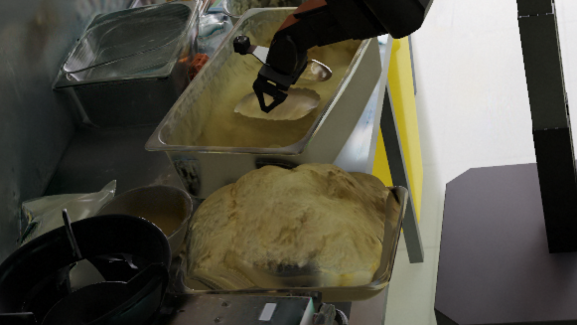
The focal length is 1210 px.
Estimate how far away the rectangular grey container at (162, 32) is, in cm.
258.3
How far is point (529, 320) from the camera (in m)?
2.669
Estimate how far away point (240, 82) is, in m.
2.485
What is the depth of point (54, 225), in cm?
216.2
